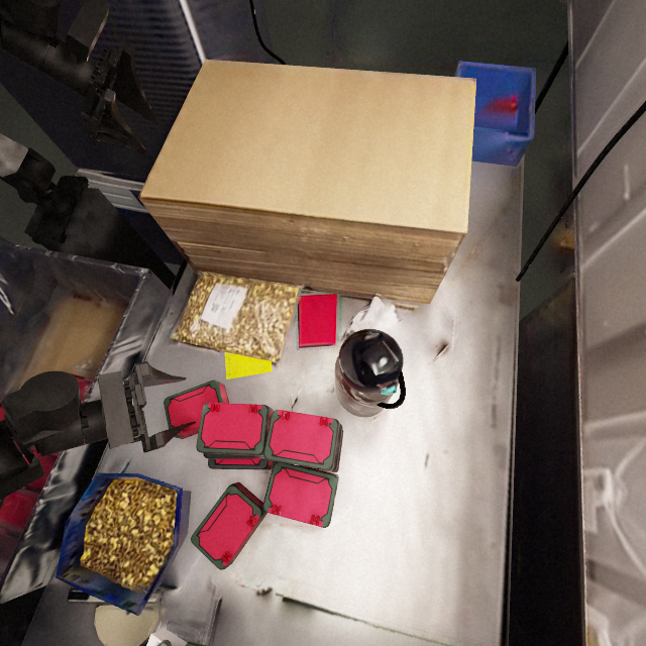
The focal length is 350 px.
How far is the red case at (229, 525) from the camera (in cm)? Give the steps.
True size ≈ 7.5 cm
Endpoints: (210, 511), (248, 539)
Size in the image = √((248 − 210)² + (539 − 511)²) = 47 px
Depth = focal length × true size ÷ size in the image = 350 × 7.5 ÷ 47 = 55.9 cm
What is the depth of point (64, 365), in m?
0.845
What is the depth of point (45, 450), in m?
0.452
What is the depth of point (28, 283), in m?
0.737
